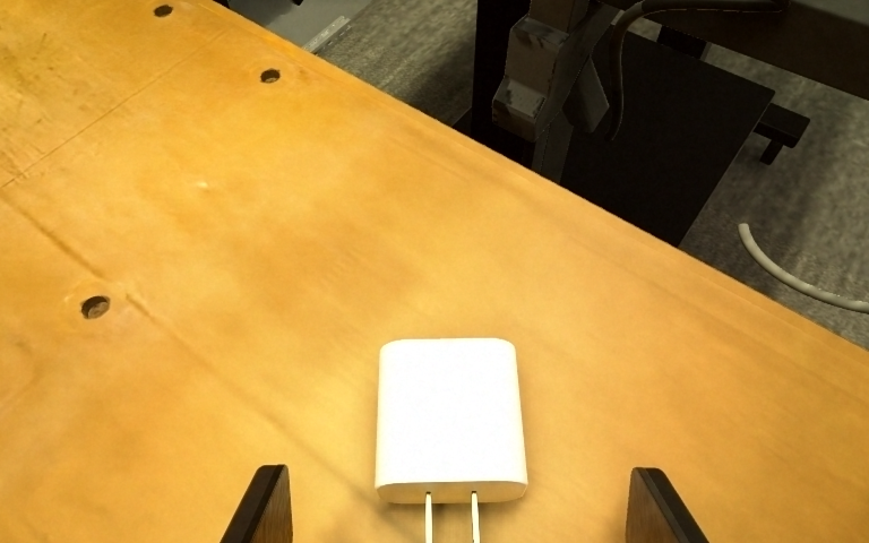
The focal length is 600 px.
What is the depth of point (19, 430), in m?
0.197
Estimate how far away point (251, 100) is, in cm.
27.8
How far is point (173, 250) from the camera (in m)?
0.234
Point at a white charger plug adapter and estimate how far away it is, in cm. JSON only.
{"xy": [445, 395], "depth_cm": 17.2}
